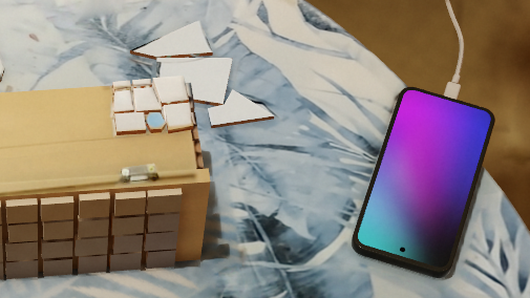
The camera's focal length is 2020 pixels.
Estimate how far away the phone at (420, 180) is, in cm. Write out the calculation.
Actual size ≈ 7.5 cm
Endpoints: (375, 166), (472, 196)
Size in the image = √((472 − 375)² + (196 − 166)²) = 102 px
Distance from the camera = focal length × actual size / size in the image = 2020 × 7.5 / 102 = 148.5 cm
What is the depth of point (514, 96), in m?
2.466
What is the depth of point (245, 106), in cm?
155.3
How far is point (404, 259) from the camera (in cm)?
148.1
